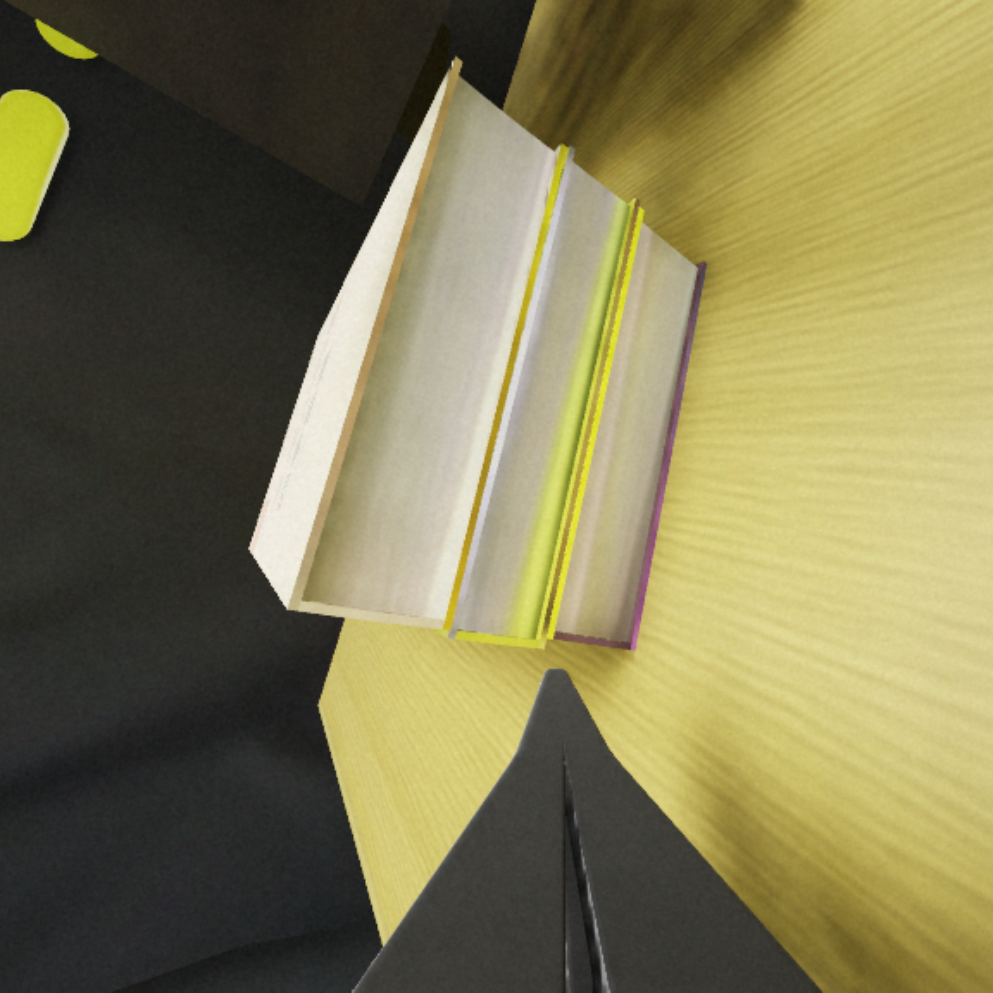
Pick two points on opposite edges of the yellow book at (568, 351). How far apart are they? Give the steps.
Actual span: about 16.9 cm
Endpoints: (486, 642), (613, 193)
Span in the image = sqrt((613 - 486)^2 + (642 - 193)^2) = 467 px
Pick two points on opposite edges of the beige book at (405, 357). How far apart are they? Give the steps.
Actual span: about 16.6 cm
Endpoints: (343, 616), (471, 86)
Span in the image = sqrt((471 - 343)^2 + (616 - 86)^2) = 545 px
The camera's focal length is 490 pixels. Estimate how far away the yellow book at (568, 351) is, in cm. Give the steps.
Depth = focal length * actual span / span in the image = 490 * 16.9 / 467 = 17.7 cm
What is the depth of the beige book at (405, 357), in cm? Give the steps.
Depth = focal length * actual span / span in the image = 490 * 16.6 / 545 = 14.9 cm
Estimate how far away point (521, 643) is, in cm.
15.5
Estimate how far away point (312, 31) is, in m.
0.258
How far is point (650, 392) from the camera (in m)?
0.193
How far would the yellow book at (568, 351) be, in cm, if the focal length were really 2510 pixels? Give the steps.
Depth = focal length * actual span / span in the image = 2510 * 16.9 / 467 = 90.8 cm
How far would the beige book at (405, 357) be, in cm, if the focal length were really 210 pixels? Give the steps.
Depth = focal length * actual span / span in the image = 210 * 16.6 / 545 = 6.4 cm
